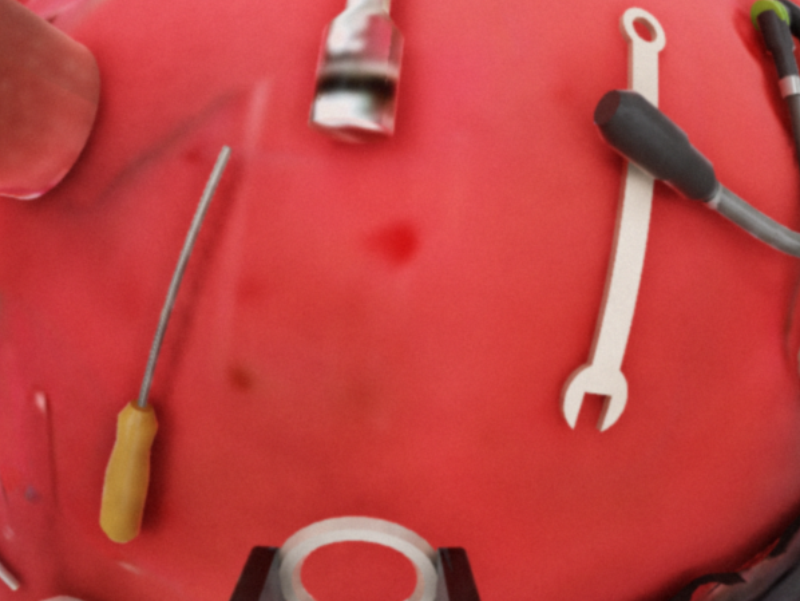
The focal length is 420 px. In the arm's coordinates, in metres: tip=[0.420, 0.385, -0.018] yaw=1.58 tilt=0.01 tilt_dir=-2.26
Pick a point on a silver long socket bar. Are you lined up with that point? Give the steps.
Silver long socket bar: at (369, 103)
Where the gripper would land: (364, 499)
Error right in the picture ≈ 0.002 m
Error up in the picture ≈ 0.115 m
Picture right, in the arm's axes = (cos(yaw), sin(yaw)) = (cos(1.58), sin(1.58)) = (-0.009, 1.000)
Picture up, in the arm's axes = (-sin(yaw), cos(yaw)) = (-1.000, -0.009)
Move = error right * picture right + error up * picture up = 0.002 * (-0.009, 1.000) + 0.115 * (-1.000, -0.009) = (-0.115, 0.001) m
New position = tip + move = (0.420, 0.385) + (-0.115, 0.001) = (0.305, 0.386) m
Distance to move = sqrt((-0.115)^2 + 0.001^2) = 0.115 m
Lined up (within 0.02 m)? 0.115 >= 0.02, so no
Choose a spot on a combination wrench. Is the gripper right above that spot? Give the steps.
Combination wrench: at (591, 376)
Where the gripper would land: (364, 499)
Error right in the picture ≈ 0.071 m
Error up in the picture ≈ 0.041 m
Picture right, in the arm's axes = (cos(yaw), sin(yaw)) = (cos(1.58), sin(1.58)) = (-0.009, 1.000)
Picture up, in the arm's axes = (-sin(yaw), cos(yaw)) = (-1.000, -0.009)
Move = error right * picture right + error up * picture up = 0.071 * (-0.009, 1.000) + 0.041 * (-1.000, -0.009) = (-0.042, 0.071) m
New position = tip + move = (0.420, 0.385) + (-0.042, 0.071) = (0.378, 0.456) m
Distance to move = sqrt((-0.042)^2 + 0.071^2) = 0.082 m
Lined up (within 0.02 m)? 0.082 >= 0.02, so no
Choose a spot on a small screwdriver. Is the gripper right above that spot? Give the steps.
Small screwdriver: at (123, 467)
Where the gripper would land: (364, 499)
Error right in the picture ≈ -0.078 m
Error up in the picture ≈ 0.011 m
Picture right, in the arm's axes = (cos(yaw), sin(yaw)) = (cos(1.58), sin(1.58)) = (-0.009, 1.000)
Picture up, in the arm's axes = (-sin(yaw), cos(yaw)) = (-1.000, -0.009)
Move = error right * picture right + error up * picture up = -0.078 * (-0.009, 1.000) + 0.011 * (-1.000, -0.009) = (-0.010, -0.078) m
New position = tip + move = (0.420, 0.385) + (-0.010, -0.078) = (0.410, 0.307) m
Distance to move = sqrt((-0.010)^2 + (-0.078)^2) = 0.079 m
Lined up (within 0.02 m)? 0.079 >= 0.02, so no
